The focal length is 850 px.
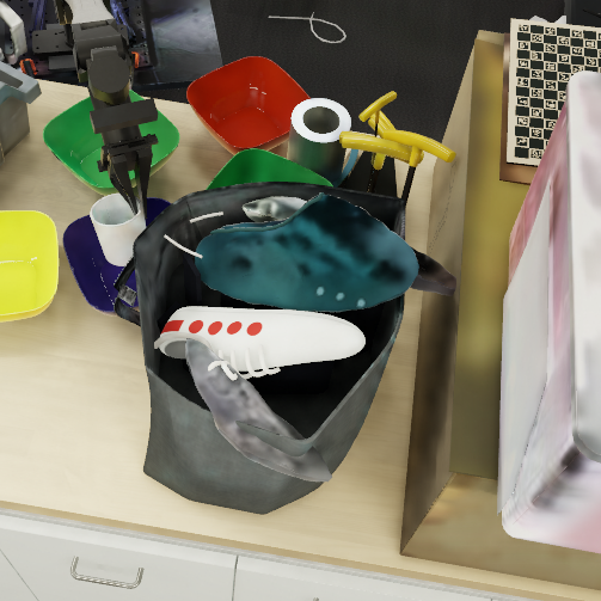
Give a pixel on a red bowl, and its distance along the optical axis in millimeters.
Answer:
(231, 115), 1620 millimeters

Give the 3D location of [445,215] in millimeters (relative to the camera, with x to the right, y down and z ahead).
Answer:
(227, -133, 1336)

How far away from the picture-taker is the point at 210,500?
1.191 metres

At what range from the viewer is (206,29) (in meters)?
1.907

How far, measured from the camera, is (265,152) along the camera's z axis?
1474mm

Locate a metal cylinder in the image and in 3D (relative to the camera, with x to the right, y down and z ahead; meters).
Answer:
(325, 115), at (0.043, -0.318, 1.459)

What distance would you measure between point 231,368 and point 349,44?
2264mm

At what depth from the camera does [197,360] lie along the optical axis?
104.4cm

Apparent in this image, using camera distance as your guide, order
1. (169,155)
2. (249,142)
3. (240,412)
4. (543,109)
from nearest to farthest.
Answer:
(240,412) < (543,109) < (169,155) < (249,142)

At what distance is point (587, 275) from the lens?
744 mm

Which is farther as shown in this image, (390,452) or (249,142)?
(249,142)

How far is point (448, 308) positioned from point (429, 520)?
280 millimetres

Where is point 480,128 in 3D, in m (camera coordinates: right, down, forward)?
(0.255, -0.243, 1.203)

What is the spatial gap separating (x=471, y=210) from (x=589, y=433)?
0.509 meters

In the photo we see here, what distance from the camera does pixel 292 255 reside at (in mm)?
1074

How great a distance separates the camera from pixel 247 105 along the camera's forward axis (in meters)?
1.634

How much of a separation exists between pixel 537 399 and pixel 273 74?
989mm

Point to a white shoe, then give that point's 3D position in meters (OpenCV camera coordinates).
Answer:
(265,349), at (-0.043, 0.060, 1.045)

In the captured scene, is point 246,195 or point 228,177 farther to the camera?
point 228,177

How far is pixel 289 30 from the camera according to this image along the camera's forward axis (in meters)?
3.067
